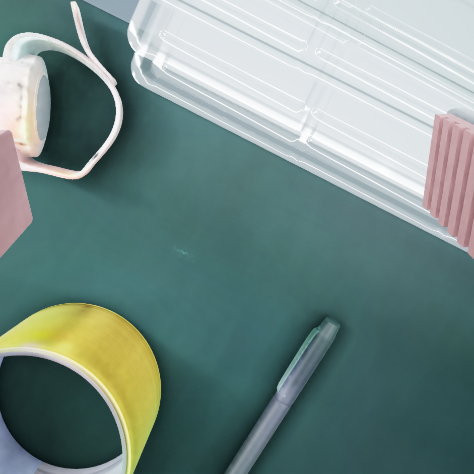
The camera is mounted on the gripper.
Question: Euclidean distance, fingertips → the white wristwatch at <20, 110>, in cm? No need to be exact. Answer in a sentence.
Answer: The distance from the fingertips to the white wristwatch at <20, 110> is 11 cm.

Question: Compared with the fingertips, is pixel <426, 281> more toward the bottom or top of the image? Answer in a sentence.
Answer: Pixel <426, 281> is nearer the bottom of the image than the fingertips.

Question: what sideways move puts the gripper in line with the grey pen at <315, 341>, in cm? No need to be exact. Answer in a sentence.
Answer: The lateral move that lines the hand up with the grey pen at <315, 341> is 4 cm right.

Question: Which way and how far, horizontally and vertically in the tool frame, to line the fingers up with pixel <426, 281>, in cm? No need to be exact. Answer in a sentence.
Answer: In the gripper's frame, pointing the fingers straight at pixel <426, 281> calls for a shift of 9 cm right and 9 cm down.

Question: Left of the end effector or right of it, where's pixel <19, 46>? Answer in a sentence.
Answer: Aligning the TCP with pixel <19, 46> requires a shift to the left.

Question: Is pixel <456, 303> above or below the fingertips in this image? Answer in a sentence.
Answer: Pixel <456, 303> appears below the fingertips in the image.

